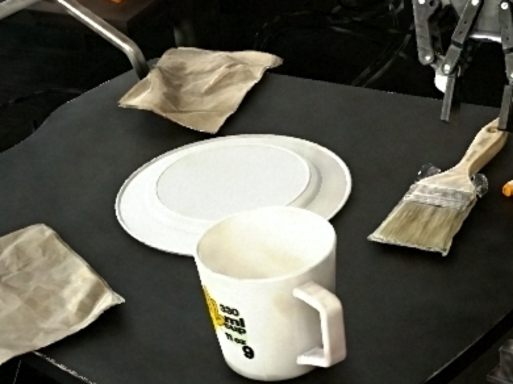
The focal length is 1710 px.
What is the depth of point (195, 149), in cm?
143.6
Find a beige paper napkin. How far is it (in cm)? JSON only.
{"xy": [30, 267], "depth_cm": 129.7}
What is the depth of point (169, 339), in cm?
120.4
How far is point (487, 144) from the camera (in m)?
1.387
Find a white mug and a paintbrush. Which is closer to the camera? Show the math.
White mug: pixel (271, 317), depth ≈ 111.2 cm
Paintbrush: pixel (429, 226), depth ≈ 128.4 cm
Comparison: 111.2 < 128.4
Closer to the camera: white mug
